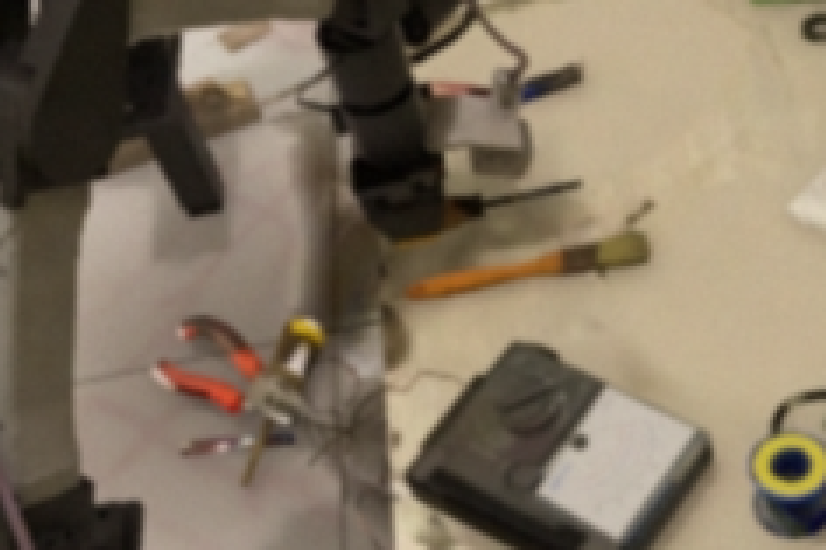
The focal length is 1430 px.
the analog multimeter near x=488, y=457 real width (millimetres):
168
the solder wire spool near x=796, y=506 compared to the orange handled pliers near x=264, y=397, nearer:
solder wire spool
Distance (the analog multimeter near x=488, y=457, the orange handled pliers near x=264, y=397) (millimetres):
364
estimated depth of the analog multimeter near x=488, y=457 (millimetres):
931
